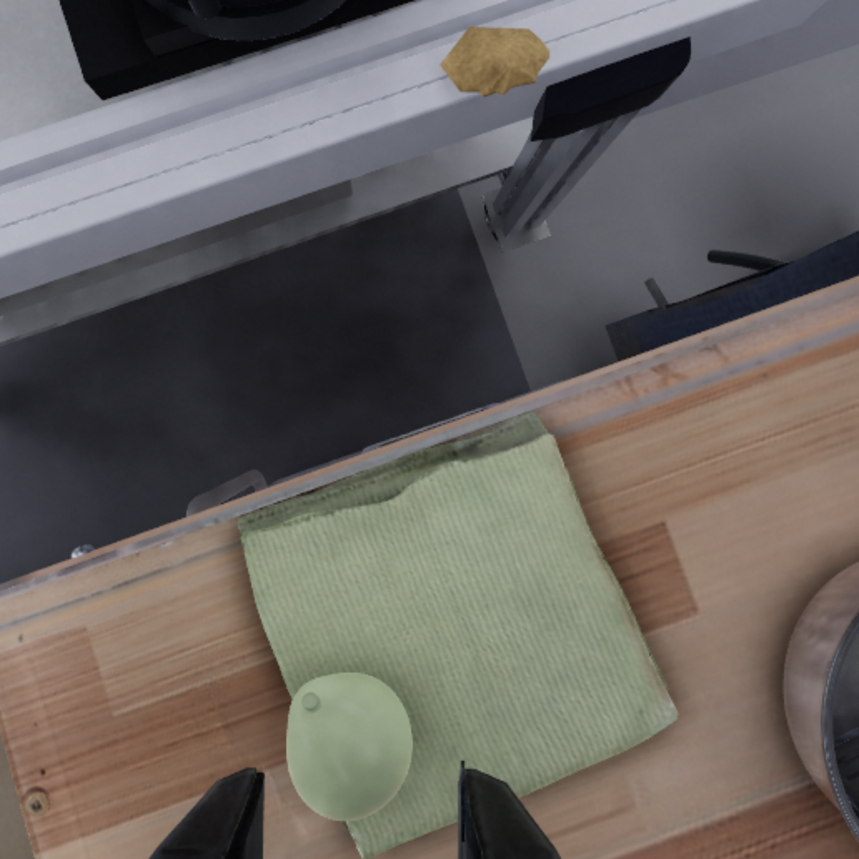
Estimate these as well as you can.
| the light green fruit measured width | 1.4 inches |
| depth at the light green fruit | 6.7 inches |
